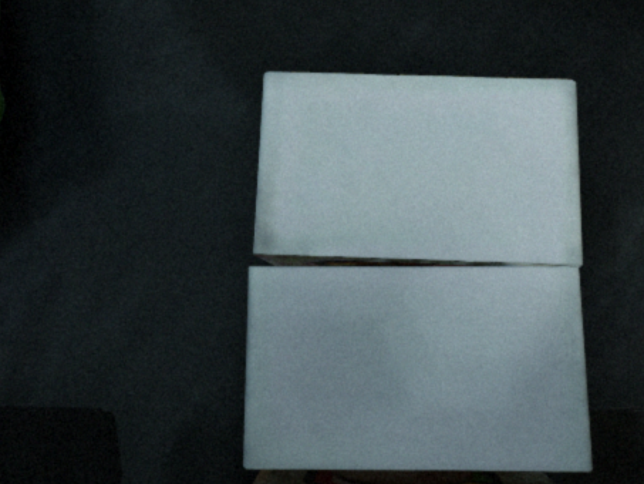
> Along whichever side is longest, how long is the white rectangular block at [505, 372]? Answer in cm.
about 3.6 centimetres
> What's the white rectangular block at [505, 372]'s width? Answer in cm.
about 2.1 centimetres
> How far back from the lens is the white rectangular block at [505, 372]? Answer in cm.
about 7.8 centimetres
